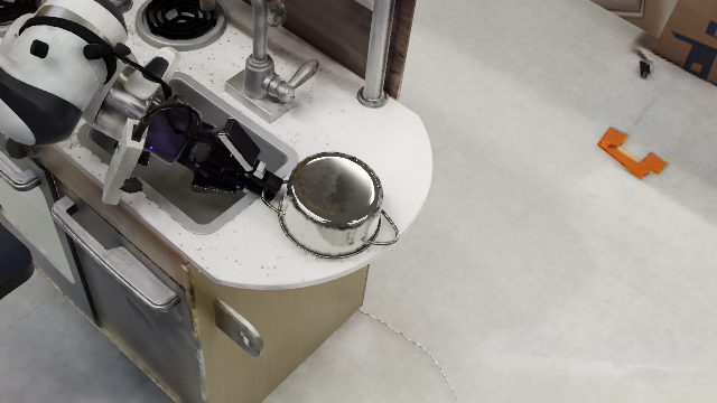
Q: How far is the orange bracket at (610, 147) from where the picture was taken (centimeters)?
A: 192.4
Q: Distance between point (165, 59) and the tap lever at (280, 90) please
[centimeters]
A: 18.5
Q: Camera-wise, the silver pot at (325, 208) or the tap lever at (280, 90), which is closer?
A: silver pot
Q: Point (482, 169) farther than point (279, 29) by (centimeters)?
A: 62.2
